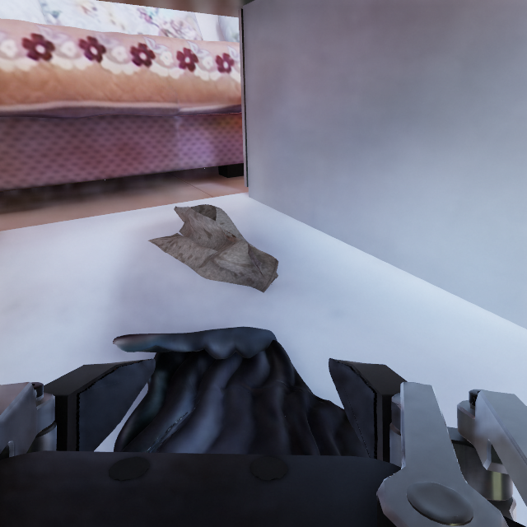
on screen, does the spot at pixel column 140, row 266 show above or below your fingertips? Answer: In the picture, the spot at pixel column 140, row 266 is above the fingertips.
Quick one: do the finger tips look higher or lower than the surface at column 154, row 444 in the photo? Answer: The finger tips are higher in the photo.
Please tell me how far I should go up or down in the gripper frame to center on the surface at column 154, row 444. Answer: You'd move 45 millimeters down.
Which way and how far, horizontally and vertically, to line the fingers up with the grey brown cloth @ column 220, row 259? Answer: Adjust 34 millimeters left and 52 millimeters up.
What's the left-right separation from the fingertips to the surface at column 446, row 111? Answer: Just about 166 millimeters right.
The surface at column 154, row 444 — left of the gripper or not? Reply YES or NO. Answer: YES
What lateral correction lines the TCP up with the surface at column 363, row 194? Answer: Estimate: 126 millimeters right.
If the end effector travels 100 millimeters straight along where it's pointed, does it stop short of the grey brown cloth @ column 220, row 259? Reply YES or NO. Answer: YES
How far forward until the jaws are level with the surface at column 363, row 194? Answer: 230 millimeters from the fingertips.
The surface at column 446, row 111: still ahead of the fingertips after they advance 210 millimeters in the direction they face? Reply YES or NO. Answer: NO
